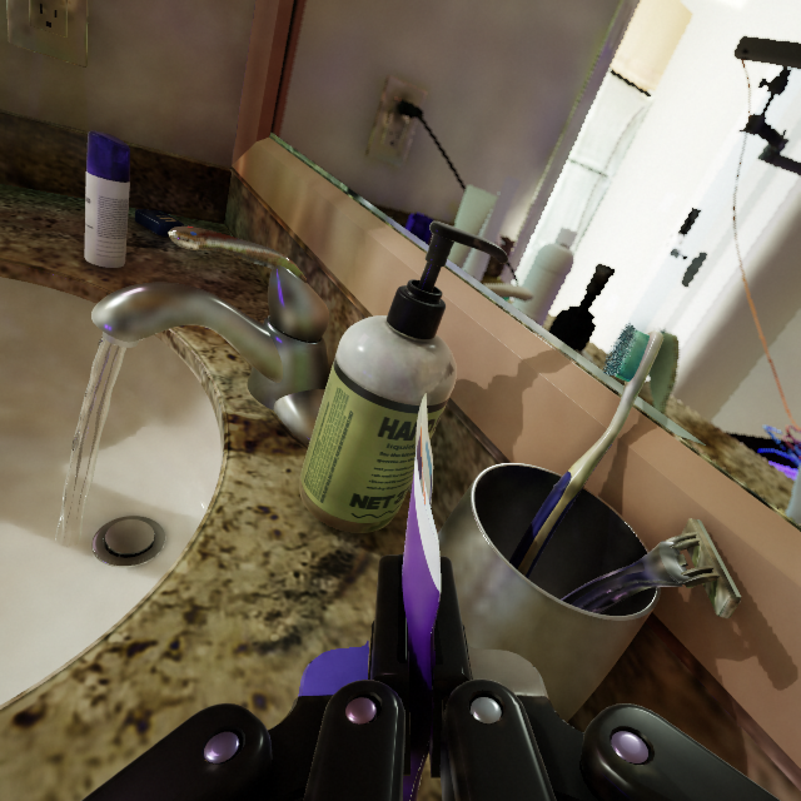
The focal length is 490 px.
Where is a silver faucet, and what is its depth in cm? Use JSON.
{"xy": [297, 362], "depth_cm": 37.0}
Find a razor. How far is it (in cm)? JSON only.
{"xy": [660, 571], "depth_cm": 17.8}
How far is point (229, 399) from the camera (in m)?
0.38
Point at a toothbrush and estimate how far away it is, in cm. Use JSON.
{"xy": [532, 543], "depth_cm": 21.5}
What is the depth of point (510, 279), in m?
0.29
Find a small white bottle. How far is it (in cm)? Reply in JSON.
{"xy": [110, 197], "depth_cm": 45.9}
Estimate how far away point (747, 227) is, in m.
0.19
